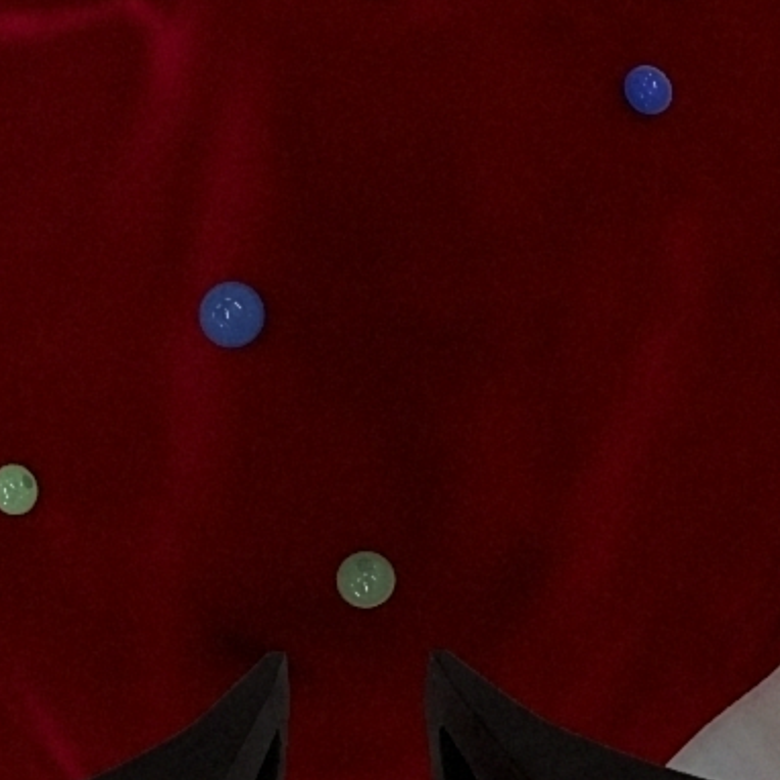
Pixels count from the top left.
[request] how far to strafe and how far to raise or lower to aim at the blue marble at (223, 323)
A) 2.6 cm to the right; 6.5 cm down B) 2.6 cm to the right; 6.5 cm up C) 2.6 cm to the left; 6.5 cm up D) 2.6 cm to the left; 6.5 cm down
[reply] C
[request] Compare the green marble at (356, 574) and pixel (358, 172): which is nearer the fingertips?
A) the green marble at (356, 574) B) pixel (358, 172)
[reply] A
[request] In the wrist camera, up or down from the end effector centerline, how far is pixel (727, 68)?
A) 15.6 cm down B) 15.6 cm up
[reply] B
[request] How far to the side of the end effector does pixel (727, 68) lie?
A) 12.8 cm to the right B) 12.8 cm to the left
[reply] A
